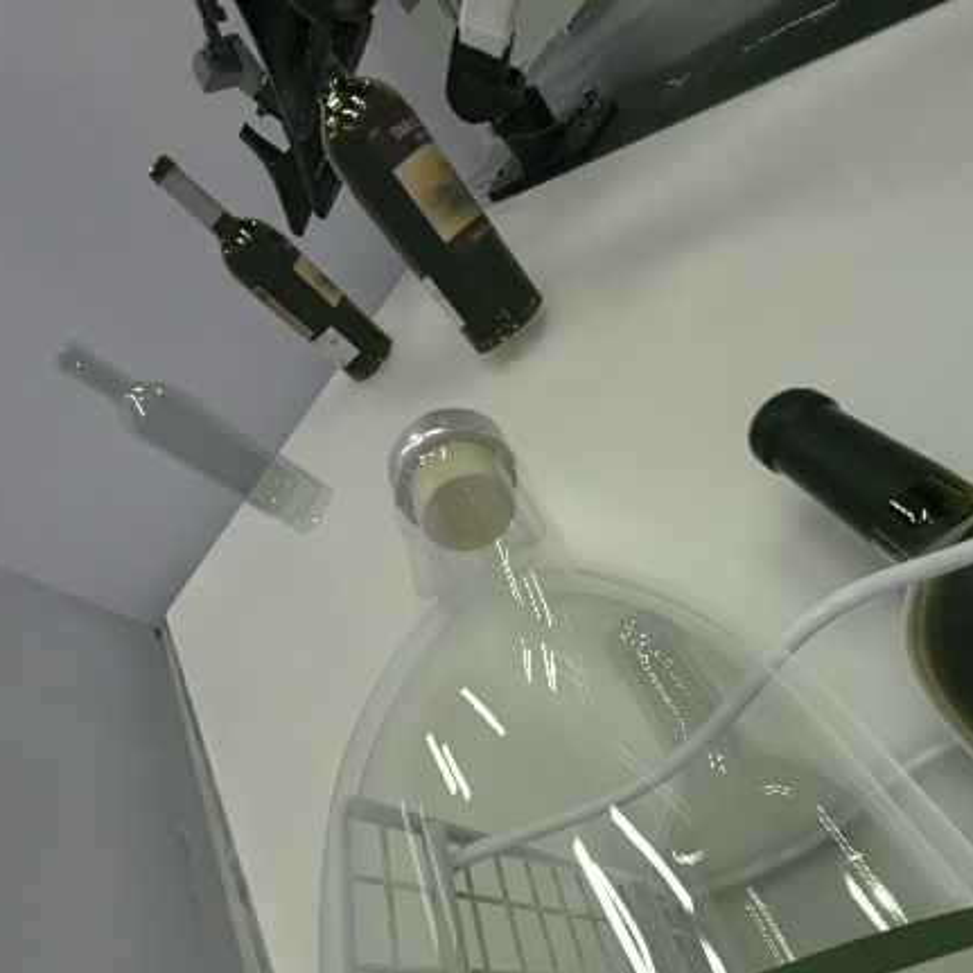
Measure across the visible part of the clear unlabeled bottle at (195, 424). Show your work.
Actual size ≈ 5.8 cm
Endpoints: (173, 458), (209, 404)
Apparent size = sqrt((209 - 173)^2 + (458 - 404)^2) = 65 px
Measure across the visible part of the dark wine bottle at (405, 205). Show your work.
Actual size ≈ 7.3 cm
Endpoints: (377, 227), (454, 169)
Apparent size = sqrt((454 - 377)^2 + (227 - 169)^2) = 96 px
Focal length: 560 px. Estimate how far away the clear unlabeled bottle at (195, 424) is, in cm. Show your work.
Depth = focal length * actual size / apparent size = 560 * 5.8 / 65 = 50.0 cm
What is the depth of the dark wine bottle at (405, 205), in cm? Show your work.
Depth = focal length * actual size / apparent size = 560 * 7.3 / 96 = 42.6 cm
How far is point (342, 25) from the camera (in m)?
0.406
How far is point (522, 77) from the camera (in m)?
0.646
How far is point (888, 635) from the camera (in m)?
0.197
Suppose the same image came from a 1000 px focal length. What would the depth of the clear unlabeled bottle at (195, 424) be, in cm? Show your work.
Depth = focal length * actual size / apparent size = 1000 * 5.8 / 65 = 89.2 cm
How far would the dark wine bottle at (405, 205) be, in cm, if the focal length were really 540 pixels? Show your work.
Depth = focal length * actual size / apparent size = 540 * 7.3 / 96 = 41.1 cm
